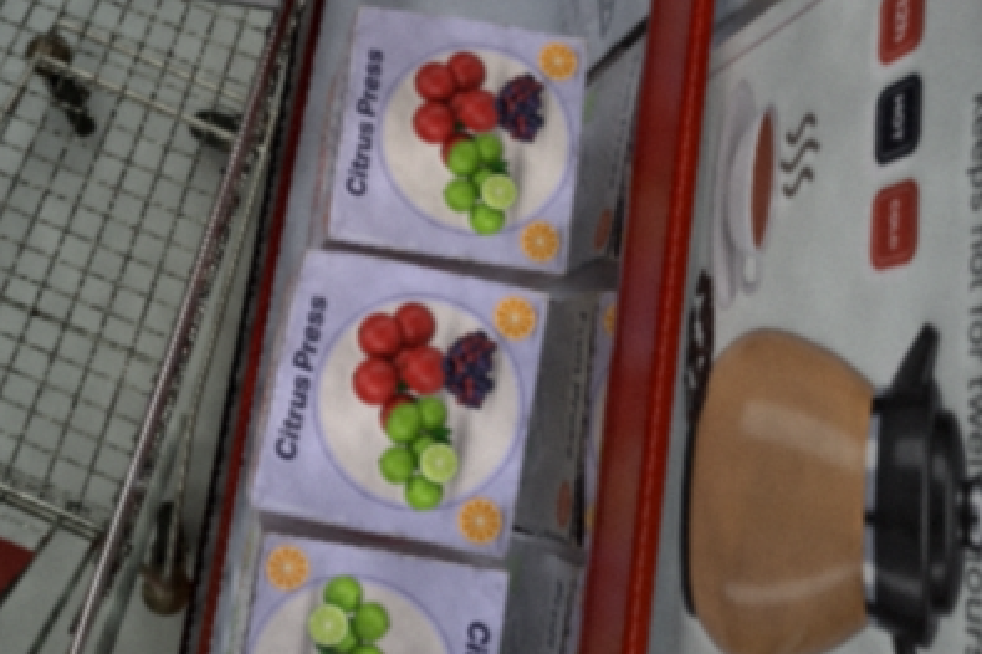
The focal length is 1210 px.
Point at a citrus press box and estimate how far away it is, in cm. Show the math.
Position in the image: (349, 406)
Edges: (373, 531), (427, 266)
Span in the image = sqrt((427 - 373)**2 + (531 - 266)**2) = 270 px
Actual span ~ 11.4 cm
Depth = focal length * actual span / span in the image = 1210 * 11.4 / 270 = 51.1 cm
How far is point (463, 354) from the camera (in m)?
0.526
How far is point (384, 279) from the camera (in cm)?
53.0
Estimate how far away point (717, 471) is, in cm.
32.0
